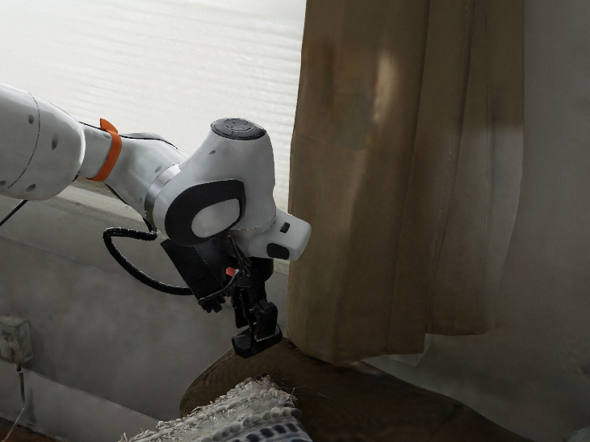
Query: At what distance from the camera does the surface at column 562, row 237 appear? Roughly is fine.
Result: The depth of the surface at column 562, row 237 is 1.5 m.
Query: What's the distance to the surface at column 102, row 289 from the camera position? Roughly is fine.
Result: In camera coordinates, the surface at column 102, row 289 has a depth of 2.0 m.
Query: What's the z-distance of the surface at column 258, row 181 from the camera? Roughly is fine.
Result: Relative to the camera, the surface at column 258, row 181 sits at a depth of 1.2 m.
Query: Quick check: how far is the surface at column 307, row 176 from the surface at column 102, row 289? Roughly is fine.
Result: The vector from the surface at column 307, row 176 to the surface at column 102, row 289 has a length of 0.9 m.
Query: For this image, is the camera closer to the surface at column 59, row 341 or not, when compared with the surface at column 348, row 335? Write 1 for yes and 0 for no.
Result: 0
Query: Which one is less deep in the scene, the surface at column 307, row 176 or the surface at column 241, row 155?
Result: Looking at the surface at column 307, row 176 and the surface at column 241, row 155, the camera sits closer to the surface at column 241, row 155.
